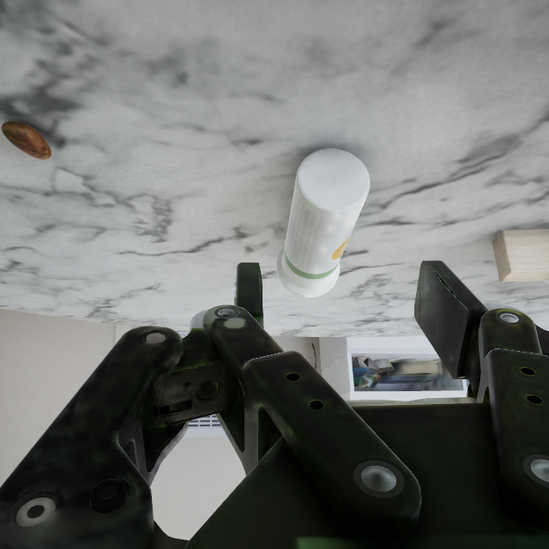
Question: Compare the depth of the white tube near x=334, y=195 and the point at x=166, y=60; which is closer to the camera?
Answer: The point at x=166, y=60.

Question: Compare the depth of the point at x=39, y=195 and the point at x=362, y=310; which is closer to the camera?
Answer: The point at x=39, y=195.

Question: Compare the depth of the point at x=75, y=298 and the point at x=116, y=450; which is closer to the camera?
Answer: The point at x=116, y=450.

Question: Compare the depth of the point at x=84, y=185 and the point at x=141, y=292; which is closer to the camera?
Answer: The point at x=84, y=185.

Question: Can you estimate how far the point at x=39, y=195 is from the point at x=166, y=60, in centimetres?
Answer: 10.8 centimeters.

